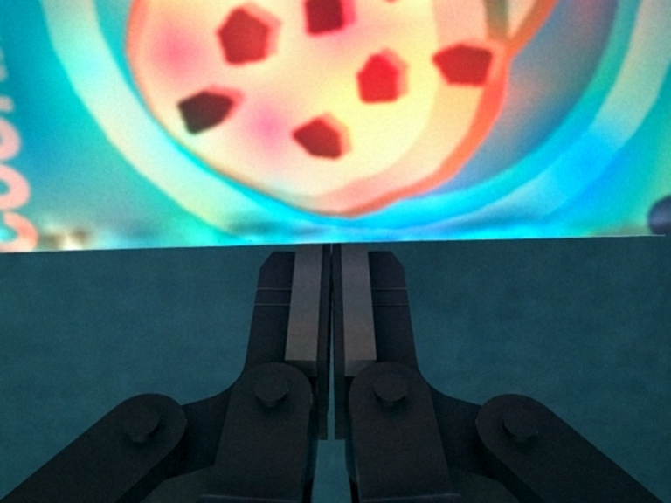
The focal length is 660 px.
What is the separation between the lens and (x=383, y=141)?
10.9 cm

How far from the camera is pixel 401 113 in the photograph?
0.108m

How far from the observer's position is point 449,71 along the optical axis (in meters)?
0.106

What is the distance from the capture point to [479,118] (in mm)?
108

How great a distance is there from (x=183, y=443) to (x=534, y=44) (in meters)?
0.081

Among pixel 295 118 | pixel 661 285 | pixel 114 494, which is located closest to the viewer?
pixel 114 494

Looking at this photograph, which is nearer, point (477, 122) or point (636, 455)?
point (477, 122)

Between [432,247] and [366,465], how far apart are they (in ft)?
0.583

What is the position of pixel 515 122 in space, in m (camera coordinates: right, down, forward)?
(0.030, -0.021, 0.109)

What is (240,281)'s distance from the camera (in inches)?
10.53

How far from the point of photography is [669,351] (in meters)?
0.276

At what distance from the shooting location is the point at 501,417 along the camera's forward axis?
95mm

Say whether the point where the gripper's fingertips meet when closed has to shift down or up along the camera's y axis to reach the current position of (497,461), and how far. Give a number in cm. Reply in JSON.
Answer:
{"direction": "down", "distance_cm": 2.3}

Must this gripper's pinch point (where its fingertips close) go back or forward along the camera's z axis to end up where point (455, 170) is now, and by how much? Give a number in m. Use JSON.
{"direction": "back", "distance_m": 0.023}

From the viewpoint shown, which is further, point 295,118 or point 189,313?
point 189,313

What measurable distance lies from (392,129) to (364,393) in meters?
0.043

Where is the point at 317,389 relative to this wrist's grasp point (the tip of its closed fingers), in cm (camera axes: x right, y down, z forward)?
(-0.2, 1.7, -2.5)

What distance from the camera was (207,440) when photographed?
0.098m

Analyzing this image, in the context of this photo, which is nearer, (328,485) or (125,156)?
(125,156)

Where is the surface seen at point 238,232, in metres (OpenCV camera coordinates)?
(-0.017, -0.003, 0.113)

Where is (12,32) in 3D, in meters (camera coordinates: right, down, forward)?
(-0.050, -0.034, 0.103)

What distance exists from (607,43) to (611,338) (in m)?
0.196

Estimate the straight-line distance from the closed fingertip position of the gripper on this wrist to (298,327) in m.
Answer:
0.026

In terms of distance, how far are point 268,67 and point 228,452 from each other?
0.059 m

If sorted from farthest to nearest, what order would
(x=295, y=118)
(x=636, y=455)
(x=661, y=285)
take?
(x=636, y=455), (x=661, y=285), (x=295, y=118)

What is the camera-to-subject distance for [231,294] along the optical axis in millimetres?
270

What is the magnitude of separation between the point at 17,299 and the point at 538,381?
22.1 centimetres
